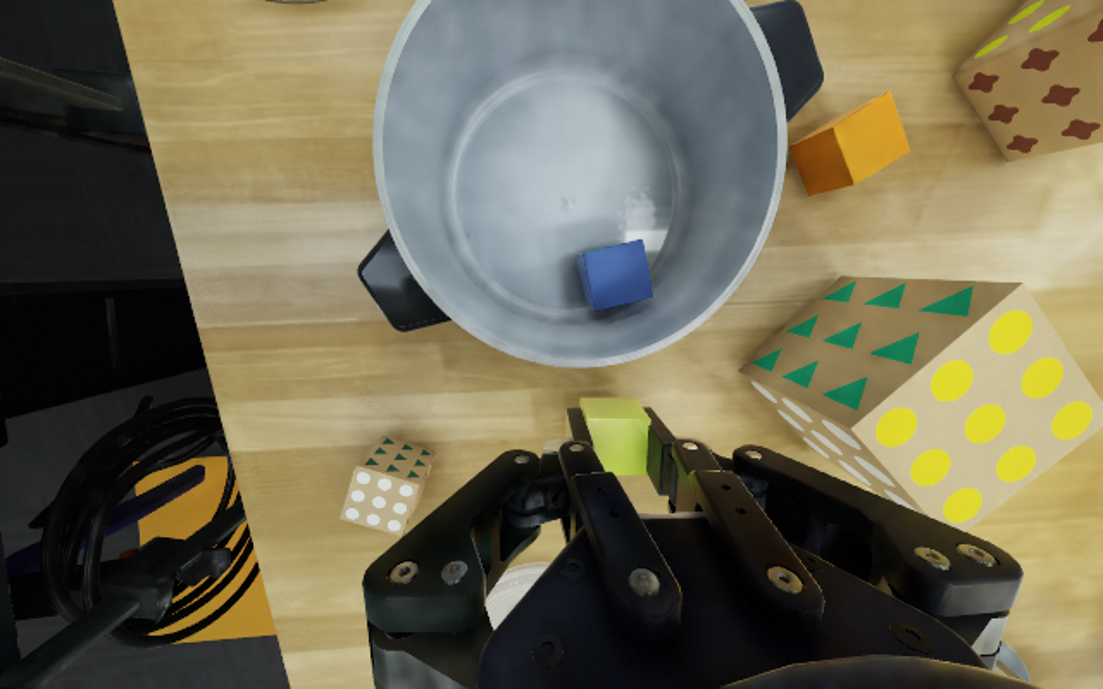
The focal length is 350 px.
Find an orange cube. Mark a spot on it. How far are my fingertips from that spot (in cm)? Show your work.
Where the fingertips would meet: pixel (609, 427), depth ≈ 16.6 cm
Orange cube: pixel (860, 135), depth ≈ 14.2 cm
Ahead = object depth - fingertip depth = 14.2 - 16.6 = -2.4 cm
Right of the fingertips ≈ 9.7 cm
Down from the fingertips ≈ -12.2 cm
Straight-line distance = √(ahead² + right² + down²) = √((-2.4)² + 9.7² + (-12.2)²) = 15.8 cm
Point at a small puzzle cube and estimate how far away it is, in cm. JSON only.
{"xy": [380, 476], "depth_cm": 16.0}
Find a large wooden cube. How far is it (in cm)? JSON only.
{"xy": [909, 386], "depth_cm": 11.9}
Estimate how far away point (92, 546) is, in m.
0.204
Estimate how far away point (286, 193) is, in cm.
15.9
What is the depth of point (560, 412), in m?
0.189
